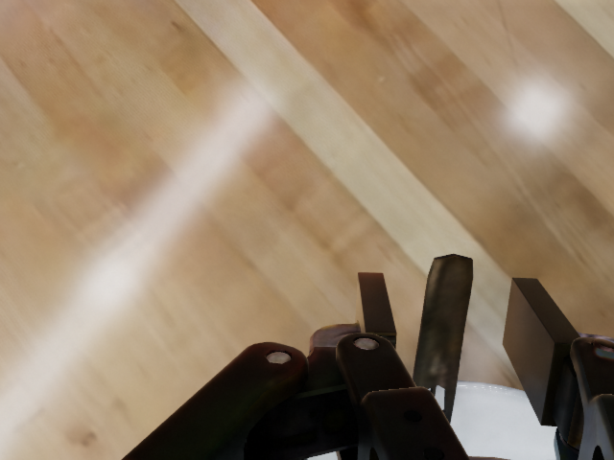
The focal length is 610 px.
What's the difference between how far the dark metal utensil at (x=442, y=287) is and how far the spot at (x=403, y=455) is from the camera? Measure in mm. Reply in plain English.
Along the optical axis, the dark metal utensil at (x=442, y=287) lies beyond the spot at (x=403, y=455) by 76 mm.
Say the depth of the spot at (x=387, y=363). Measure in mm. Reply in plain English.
Judging by eye, the spot at (x=387, y=363) is 116 mm from the camera.
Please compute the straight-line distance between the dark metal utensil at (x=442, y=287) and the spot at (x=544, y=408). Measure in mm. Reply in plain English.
The actual distance between the dark metal utensil at (x=442, y=287) and the spot at (x=544, y=408) is close to 40 mm.
